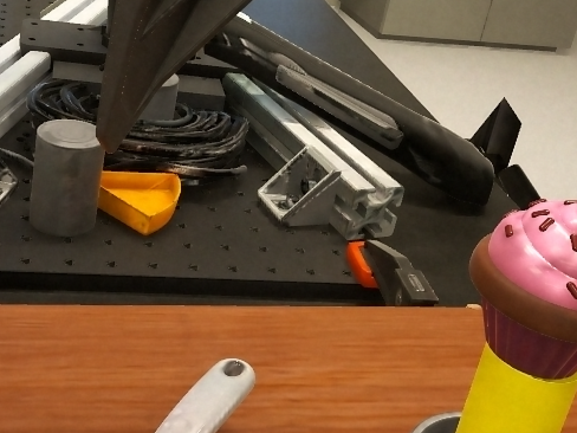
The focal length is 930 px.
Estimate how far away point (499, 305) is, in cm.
26.5
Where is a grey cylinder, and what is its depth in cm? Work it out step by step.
Location: (71, 157)
Endpoints: (62, 236), (72, 119)
Span in the image = sqrt((72 - 62)^2 + (236 - 119)^2) = 117 px
Physical span ≈ 7.3 cm
Distance from the camera = focal length * physical span / span in the image = 930 * 7.3 / 117 = 58.0 cm
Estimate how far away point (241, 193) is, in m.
0.68
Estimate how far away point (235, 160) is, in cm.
71.5
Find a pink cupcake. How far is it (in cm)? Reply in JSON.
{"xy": [533, 318], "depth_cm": 25.9}
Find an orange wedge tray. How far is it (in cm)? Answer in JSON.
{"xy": [141, 199], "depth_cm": 62.7}
